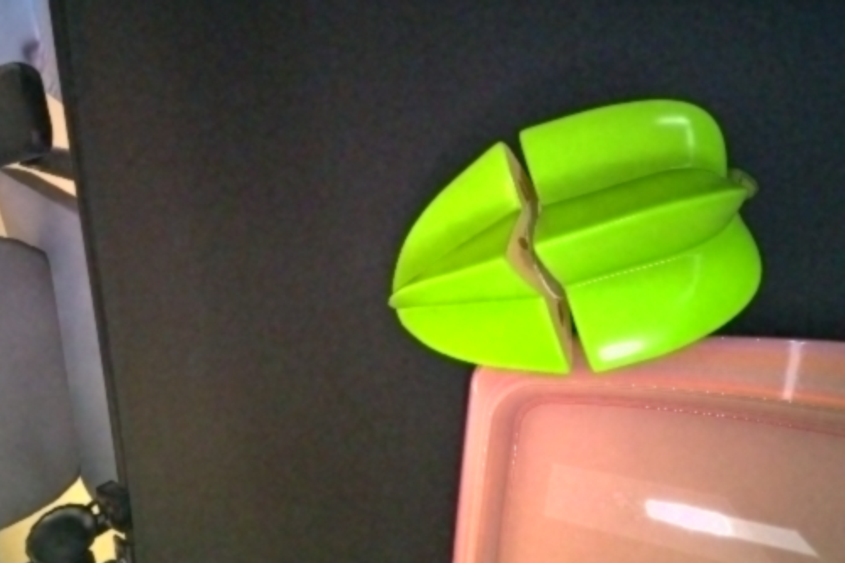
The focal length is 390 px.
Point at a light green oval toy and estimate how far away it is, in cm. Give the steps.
Position in the image: (636, 181)
Edge pixels: (613, 104), (682, 346)
Apparent size = sqrt((682 - 613)^2 + (346 - 104)^2) = 252 px
Physical size: about 4.5 cm
Depth = focal length * physical size / apparent size = 390 * 4.5 / 252 = 7.0 cm
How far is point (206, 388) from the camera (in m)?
0.18
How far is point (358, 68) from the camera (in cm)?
12.7
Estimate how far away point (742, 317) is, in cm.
9.0
